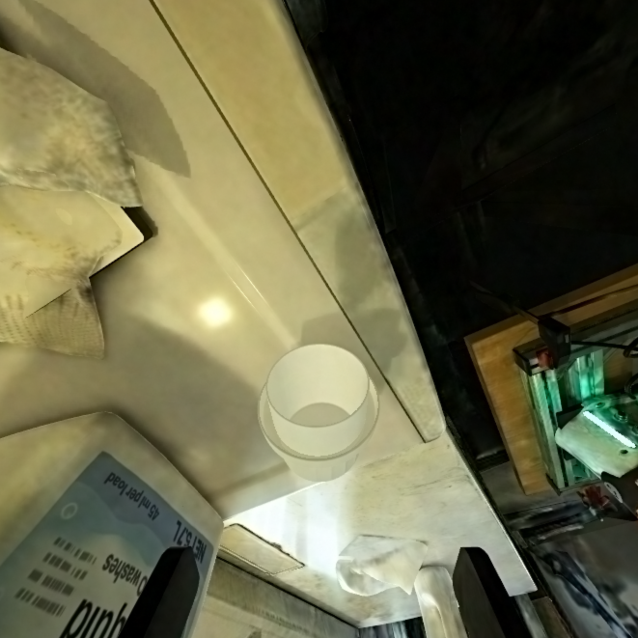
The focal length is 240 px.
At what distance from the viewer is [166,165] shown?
0.124 m

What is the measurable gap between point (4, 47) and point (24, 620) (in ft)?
0.875

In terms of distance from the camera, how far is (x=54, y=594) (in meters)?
0.138

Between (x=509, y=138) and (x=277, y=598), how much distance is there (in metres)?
1.655

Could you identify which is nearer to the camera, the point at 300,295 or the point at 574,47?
the point at 300,295

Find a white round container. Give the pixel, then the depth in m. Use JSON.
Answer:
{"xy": [331, 414], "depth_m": 0.185}

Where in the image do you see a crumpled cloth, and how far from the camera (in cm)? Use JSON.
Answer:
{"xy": [41, 149], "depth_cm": 9.3}

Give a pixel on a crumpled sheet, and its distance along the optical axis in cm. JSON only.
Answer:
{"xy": [396, 555], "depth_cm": 49.0}

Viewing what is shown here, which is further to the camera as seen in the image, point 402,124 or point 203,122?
point 402,124

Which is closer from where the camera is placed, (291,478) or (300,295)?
(300,295)

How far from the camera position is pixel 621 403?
1.438ft

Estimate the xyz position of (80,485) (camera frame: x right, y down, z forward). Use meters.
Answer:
(-0.154, 0.108, 0.162)

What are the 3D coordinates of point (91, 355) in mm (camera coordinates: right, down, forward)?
(-162, 25, 177)

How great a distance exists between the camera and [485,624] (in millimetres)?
63

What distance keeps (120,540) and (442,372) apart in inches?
62.61

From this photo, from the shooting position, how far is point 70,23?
0.335 feet

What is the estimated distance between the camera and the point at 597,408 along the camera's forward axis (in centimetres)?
44.6

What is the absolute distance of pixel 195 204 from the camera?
5.19 inches

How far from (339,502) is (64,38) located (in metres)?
0.553

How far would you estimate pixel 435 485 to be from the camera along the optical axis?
391 mm
